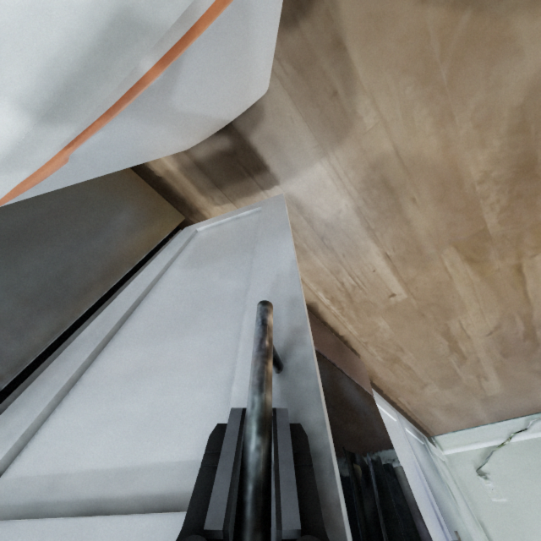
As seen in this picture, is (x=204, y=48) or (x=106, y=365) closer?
(x=204, y=48)

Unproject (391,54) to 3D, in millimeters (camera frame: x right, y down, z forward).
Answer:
(280, -498, 462)

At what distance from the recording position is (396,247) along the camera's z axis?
73.1 centimetres

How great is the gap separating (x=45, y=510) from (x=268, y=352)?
16.3 centimetres

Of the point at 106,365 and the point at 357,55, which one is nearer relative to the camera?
the point at 106,365

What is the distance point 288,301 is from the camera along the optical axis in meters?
0.181

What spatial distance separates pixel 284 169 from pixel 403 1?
396 mm

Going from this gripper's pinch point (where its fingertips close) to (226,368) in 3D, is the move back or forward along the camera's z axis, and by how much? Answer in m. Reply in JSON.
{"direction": "forward", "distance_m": 0.070}

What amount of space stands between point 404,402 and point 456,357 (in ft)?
1.749

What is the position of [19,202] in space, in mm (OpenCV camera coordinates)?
(-359, -97, 286)

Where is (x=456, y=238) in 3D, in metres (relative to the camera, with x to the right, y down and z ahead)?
(0.660, -0.112, 0.709)

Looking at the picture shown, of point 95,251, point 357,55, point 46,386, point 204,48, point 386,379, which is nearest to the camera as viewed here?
point 204,48

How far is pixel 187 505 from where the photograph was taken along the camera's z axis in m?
0.098

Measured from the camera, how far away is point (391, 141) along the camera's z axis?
55.4cm

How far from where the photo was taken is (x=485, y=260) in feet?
2.482

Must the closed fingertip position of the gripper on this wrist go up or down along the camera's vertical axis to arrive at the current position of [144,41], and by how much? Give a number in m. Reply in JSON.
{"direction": "up", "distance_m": 0.160}

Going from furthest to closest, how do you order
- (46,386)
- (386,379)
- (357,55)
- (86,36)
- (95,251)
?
(386,379), (357,55), (95,251), (46,386), (86,36)

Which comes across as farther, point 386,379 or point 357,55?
point 386,379

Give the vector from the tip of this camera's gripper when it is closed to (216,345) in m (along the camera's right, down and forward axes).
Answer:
(-0.043, -0.005, 0.093)

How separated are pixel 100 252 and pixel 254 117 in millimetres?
486

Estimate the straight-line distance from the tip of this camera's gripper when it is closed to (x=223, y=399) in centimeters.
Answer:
6.0

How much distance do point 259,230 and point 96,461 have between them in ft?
1.021

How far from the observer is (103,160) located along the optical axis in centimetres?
20.8

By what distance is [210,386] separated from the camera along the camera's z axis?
0.481 ft

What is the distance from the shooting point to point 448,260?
2.489ft

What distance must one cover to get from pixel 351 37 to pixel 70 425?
78.4cm

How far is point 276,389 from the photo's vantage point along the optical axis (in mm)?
121
